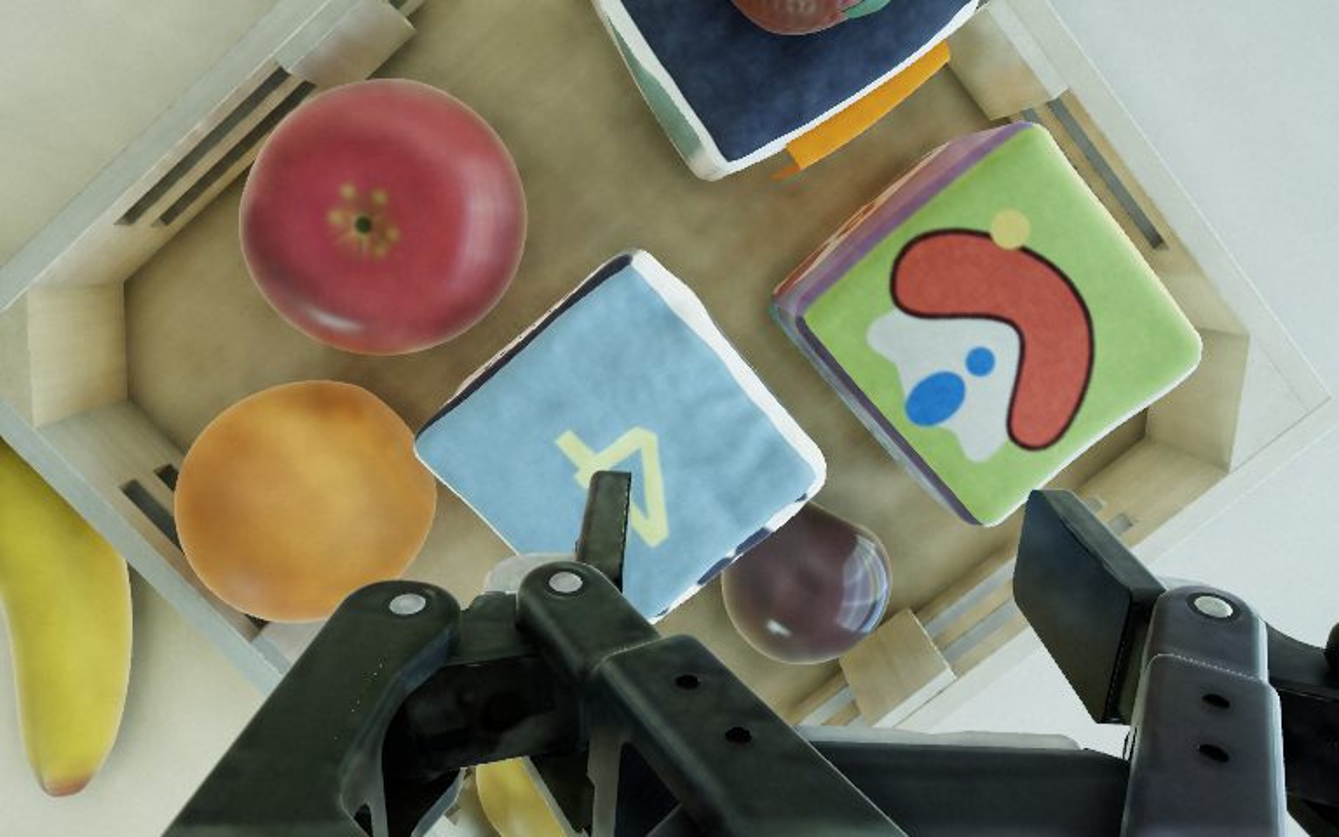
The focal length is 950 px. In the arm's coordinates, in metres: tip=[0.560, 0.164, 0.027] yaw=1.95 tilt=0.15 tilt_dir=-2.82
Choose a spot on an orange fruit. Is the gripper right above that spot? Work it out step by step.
Orange fruit: at (288, 511)
Where the gripper would land: (772, 434)
Gap right in the picture ≈ -0.128 m
Gap up in the picture ≈ -0.029 m
Picture right, in the arm's axes = (cos(yaw), sin(yaw)) = (cos(1.95), sin(1.95)) = (-0.370, 0.929)
Picture up, in the arm's axes = (-sin(yaw), cos(yaw)) = (-0.929, -0.370)
Move = gap right × picture right + gap up × picture up = -0.128 × (-0.370, 0.929) + (-0.029) × (-0.929, -0.370) = (0.074, -0.108) m
New position = tip + move = (0.560, 0.164) + (0.074, -0.108) = (0.634, 0.056) m
Length of the move = √(0.074² + (-0.108)²) = 0.131 m
Lined up (within 0.02 m)? 0.131 ≥ 0.02, so no
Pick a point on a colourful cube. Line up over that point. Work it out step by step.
Colourful cube: at (931, 304)
Where the gripper would land: (772, 434)
Gap right in the picture ≈ 0.037 m
Gap up in the picture ≈ 0.035 m
Picture right, in the arm's axes = (cos(yaw), sin(yaw)) = (cos(1.95), sin(1.95)) = (-0.370, 0.929)
Picture up, in the arm's axes = (-sin(yaw), cos(yaw)) = (-0.929, -0.370)
Move = gap right × picture right + gap up × picture up = 0.037 × (-0.370, 0.929) + 0.035 × (-0.929, -0.370) = (-0.046, 0.021) m
New position = tip + move = (0.560, 0.164) + (-0.046, 0.021) = (0.514, 0.185) m
Length of the move = √((-0.046)² + 0.021²) = 0.051 m
Lined up already (within 0.02 m)? 0.051 ≥ 0.02, so no
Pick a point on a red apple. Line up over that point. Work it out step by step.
Red apple: at (382, 208)
Where the gripper would land: (772, 434)
Gap right in the picture ≈ -0.102 m
Gap up in the picture ≈ 0.052 m
Picture right, in the arm's axes = (cos(yaw), sin(yaw)) = (cos(1.95), sin(1.95)) = (-0.370, 0.929)
Picture up, in the arm's axes = (-sin(yaw), cos(yaw)) = (-0.929, -0.370)
Move = gap right × picture right + gap up × picture up = -0.102 × (-0.370, 0.929) + 0.052 × (-0.929, -0.370) = (-0.011, -0.114) m
New position = tip + move = (0.560, 0.164) + (-0.011, -0.114) = (0.549, 0.050) m
Length of the move = √((-0.011)² + (-0.114)²) = 0.115 m
Lined up already (within 0.02 m)? 0.115 ≥ 0.02, so no
